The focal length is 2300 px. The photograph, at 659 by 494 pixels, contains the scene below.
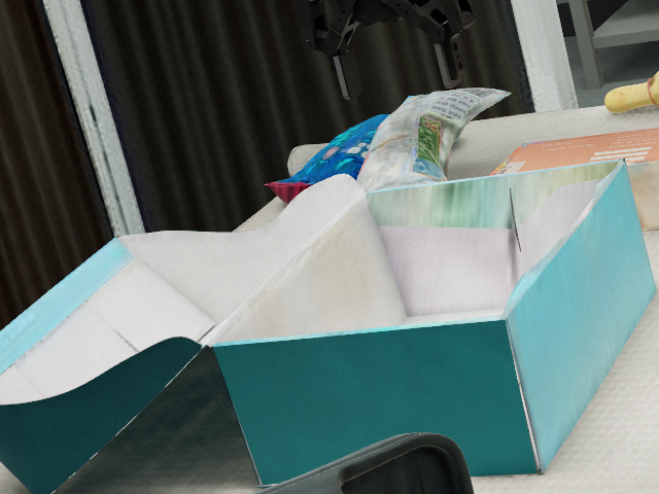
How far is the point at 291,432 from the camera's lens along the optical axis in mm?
1418

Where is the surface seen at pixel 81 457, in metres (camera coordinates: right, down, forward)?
(-0.159, 0.135, 1.476)

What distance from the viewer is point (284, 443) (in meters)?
1.423

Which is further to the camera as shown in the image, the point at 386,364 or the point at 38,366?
the point at 38,366

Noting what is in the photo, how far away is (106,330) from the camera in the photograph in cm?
166.7

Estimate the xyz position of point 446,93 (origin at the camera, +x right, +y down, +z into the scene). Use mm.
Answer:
(99, -130, 1944)

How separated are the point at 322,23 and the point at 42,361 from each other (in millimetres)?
419

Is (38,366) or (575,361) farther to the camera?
(38,366)

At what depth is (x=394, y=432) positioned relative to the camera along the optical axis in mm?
1388

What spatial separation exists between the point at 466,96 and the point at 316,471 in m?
0.794

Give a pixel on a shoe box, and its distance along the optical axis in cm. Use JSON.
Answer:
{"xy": [407, 269], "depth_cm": 165.3}

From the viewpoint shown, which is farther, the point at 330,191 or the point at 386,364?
the point at 330,191

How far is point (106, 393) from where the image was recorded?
56.74 inches

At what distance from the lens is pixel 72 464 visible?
1.482m

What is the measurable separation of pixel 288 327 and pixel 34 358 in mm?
198

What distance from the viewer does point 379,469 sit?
1.222 metres

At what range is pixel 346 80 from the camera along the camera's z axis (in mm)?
1851

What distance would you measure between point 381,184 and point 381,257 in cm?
24.1
